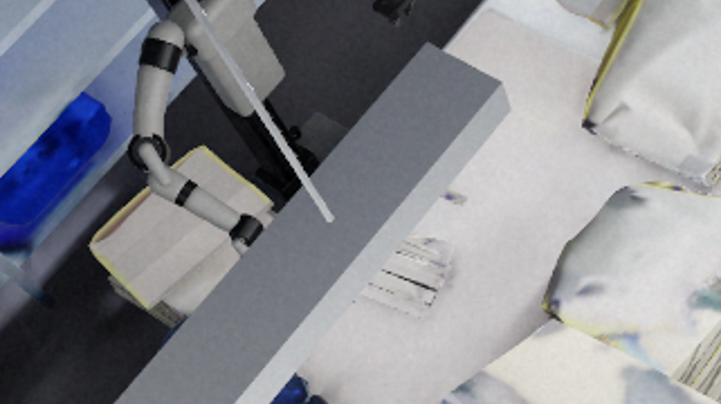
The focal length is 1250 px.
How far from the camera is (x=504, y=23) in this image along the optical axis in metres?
3.282

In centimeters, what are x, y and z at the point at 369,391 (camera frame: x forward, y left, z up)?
(286.9, -2.1, -43.7)

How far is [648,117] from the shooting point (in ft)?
9.549

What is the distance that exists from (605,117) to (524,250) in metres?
0.374

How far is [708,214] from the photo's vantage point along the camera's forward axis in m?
2.597

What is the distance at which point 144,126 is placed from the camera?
2.868 m

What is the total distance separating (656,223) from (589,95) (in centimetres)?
49.8

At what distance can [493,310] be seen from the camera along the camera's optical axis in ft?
9.449

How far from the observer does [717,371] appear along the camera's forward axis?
2.461m

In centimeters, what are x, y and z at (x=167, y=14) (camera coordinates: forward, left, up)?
(301.8, 45.6, 44.4)

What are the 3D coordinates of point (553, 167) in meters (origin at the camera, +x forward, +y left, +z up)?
(3.023, -0.471, 0.085)

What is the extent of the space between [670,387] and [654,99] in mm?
907

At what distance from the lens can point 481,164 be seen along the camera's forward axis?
308.5 centimetres

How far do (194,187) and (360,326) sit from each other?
50.6 centimetres

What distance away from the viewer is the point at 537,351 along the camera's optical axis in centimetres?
231.5

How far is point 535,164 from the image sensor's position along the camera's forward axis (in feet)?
9.977

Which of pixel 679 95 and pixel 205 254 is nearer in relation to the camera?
pixel 679 95

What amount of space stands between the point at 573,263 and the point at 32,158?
1933mm

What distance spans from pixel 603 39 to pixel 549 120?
0.271m
